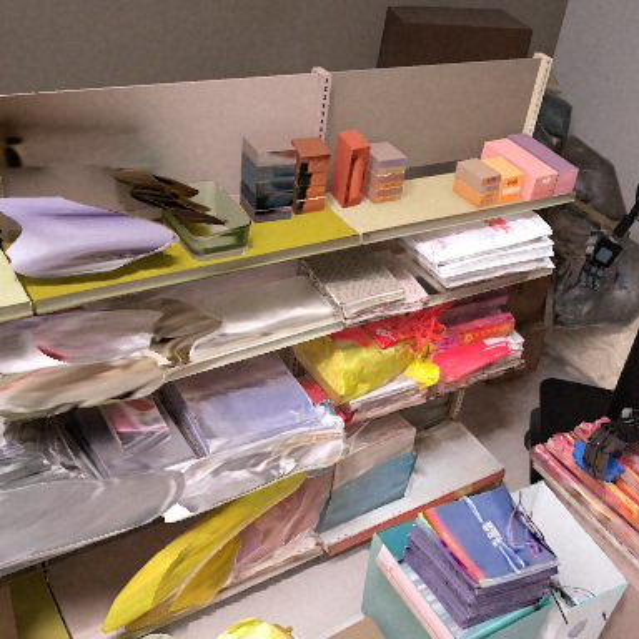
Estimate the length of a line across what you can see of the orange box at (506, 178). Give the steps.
True size ≈ 16.5 cm
Edges: (498, 156), (514, 201)
Size in pixels = √((514 - 498)² + (201 - 156)²) = 48 px
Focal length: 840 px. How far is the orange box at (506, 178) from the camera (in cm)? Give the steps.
Distance = focal length × true size / size in pixels = 840 × 16.5 / 48 = 288.8 cm
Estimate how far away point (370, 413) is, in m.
2.890
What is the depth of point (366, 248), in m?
2.784
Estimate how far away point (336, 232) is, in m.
2.428
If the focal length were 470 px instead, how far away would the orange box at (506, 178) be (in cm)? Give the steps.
Distance = focal length × true size / size in pixels = 470 × 16.5 / 48 = 161.6 cm
